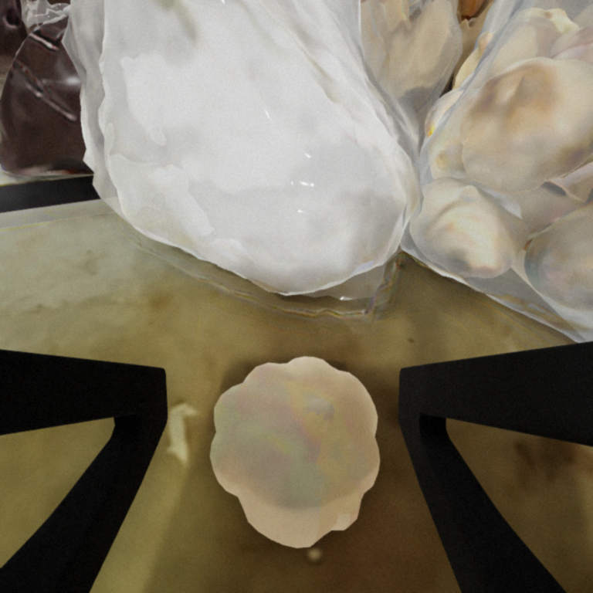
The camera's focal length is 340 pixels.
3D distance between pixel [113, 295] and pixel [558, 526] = 17 centimetres
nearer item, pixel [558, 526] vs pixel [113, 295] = pixel [558, 526]
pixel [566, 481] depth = 11 centimetres
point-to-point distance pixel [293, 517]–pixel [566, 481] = 10 centimetres
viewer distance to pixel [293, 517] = 7 centimetres
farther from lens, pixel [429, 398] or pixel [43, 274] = pixel [43, 274]
